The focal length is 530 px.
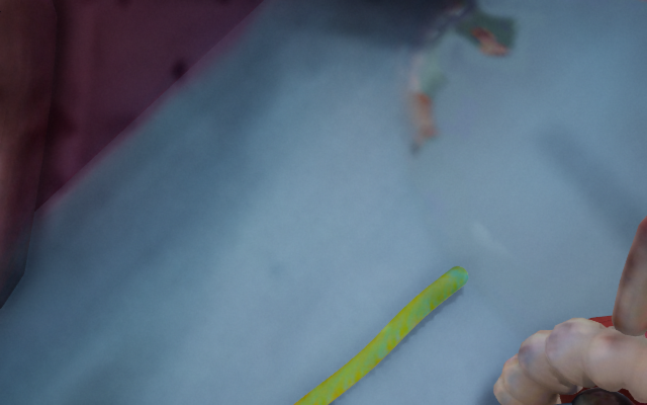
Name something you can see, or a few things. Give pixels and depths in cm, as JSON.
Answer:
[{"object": "yellow-green pipe cleaner scrap", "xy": [406, 317], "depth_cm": 12.6}]

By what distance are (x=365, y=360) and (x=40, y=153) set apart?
4.03 inches

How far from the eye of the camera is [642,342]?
8.8 cm

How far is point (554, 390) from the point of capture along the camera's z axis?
0.098m

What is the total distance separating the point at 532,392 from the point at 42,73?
14.4 cm

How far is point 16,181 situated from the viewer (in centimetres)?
13.4

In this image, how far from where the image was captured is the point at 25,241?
0.138 m

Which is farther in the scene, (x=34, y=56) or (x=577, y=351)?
(x=34, y=56)

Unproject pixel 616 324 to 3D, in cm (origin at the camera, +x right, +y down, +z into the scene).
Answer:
(4.9, 2.0, 8.9)

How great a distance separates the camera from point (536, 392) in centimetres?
10.1

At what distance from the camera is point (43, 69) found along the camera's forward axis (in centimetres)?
14.7

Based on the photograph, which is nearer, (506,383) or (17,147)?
(506,383)

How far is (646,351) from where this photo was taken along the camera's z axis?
8.6cm

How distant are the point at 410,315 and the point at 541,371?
35 millimetres

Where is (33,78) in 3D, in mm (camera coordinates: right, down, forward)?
(-77, -33, 142)

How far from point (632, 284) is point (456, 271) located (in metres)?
0.048

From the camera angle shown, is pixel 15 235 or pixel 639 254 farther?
pixel 15 235

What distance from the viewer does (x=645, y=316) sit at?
0.085 meters
